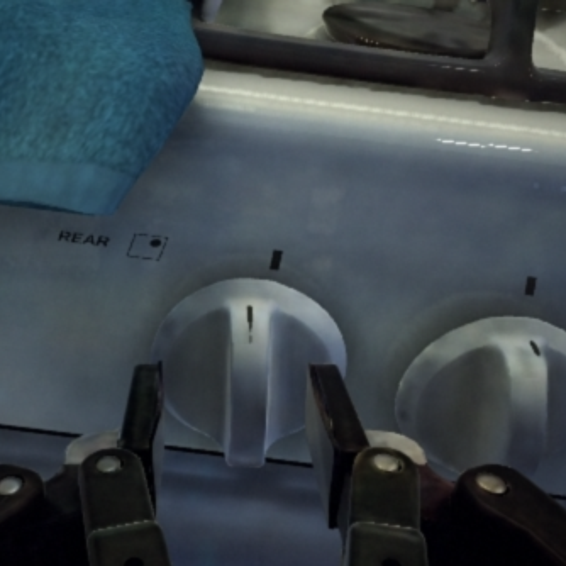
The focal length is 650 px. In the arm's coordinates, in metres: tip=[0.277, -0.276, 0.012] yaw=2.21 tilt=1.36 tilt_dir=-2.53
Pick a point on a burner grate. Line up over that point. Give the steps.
Burner grate: at (241, 48)
Going straight down, the gripper lands at: (228, 428)
Error right in the image ≈ -0.004 m
Error up in the image ≈ 0.094 m
Image right, in the arm's axes = (cos(yaw), sin(yaw)) = (cos(2.21), sin(2.21)) = (-0.597, 0.803)
Image up, in the arm's axes = (-sin(yaw), cos(yaw)) = (-0.803, -0.597)
Move = error right · image right + error up · image up = -0.004 · (-0.597, 0.803) + 0.094 · (-0.803, -0.597) = (-0.073, -0.059) m
Goal = tip + move = (0.277, -0.276) + (-0.073, -0.059) = (0.204, -0.335) m
Length of the move = √((-0.073)² + (-0.059)²) = 0.094 m
Lined up before moving (within 0.02 m)? 0.094 ≥ 0.02, so no
